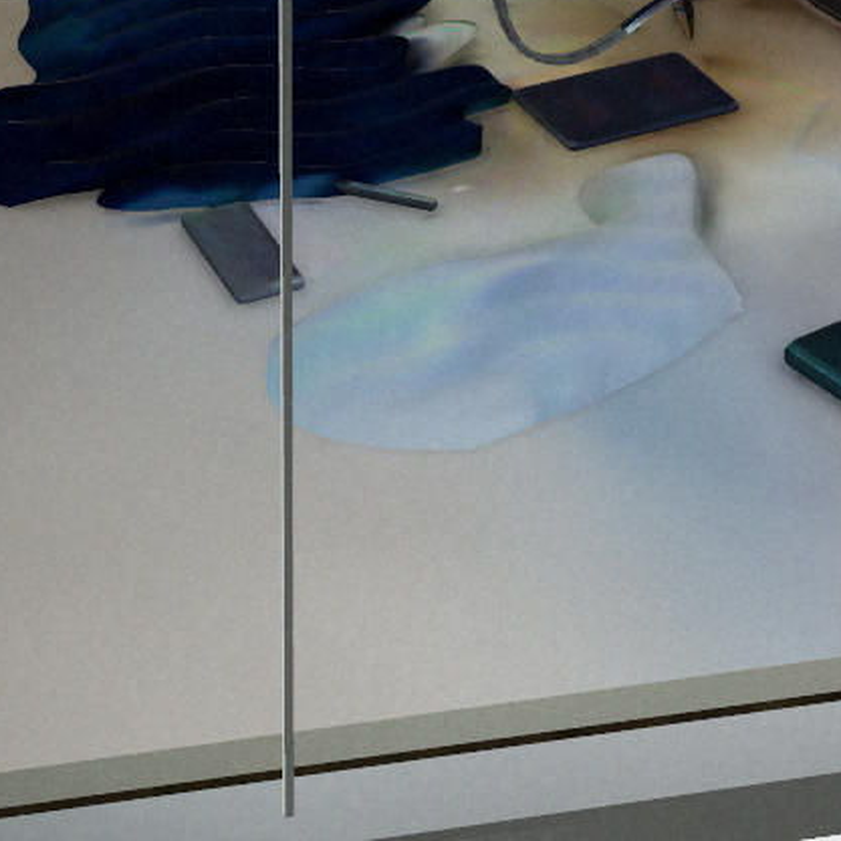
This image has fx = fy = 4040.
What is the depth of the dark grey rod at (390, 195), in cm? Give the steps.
Physical size ≈ 10.4 cm
Edge pixels: (334, 184), (437, 205)
Size in the image = √((437 − 334)² + (205 − 184)²) = 105 px
Distance from the camera = focal length × physical size / size in the image = 4040 × 10.4 / 105 = 400.2 cm
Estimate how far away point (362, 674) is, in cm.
323.0
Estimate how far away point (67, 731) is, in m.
3.155
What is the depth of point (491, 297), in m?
3.707
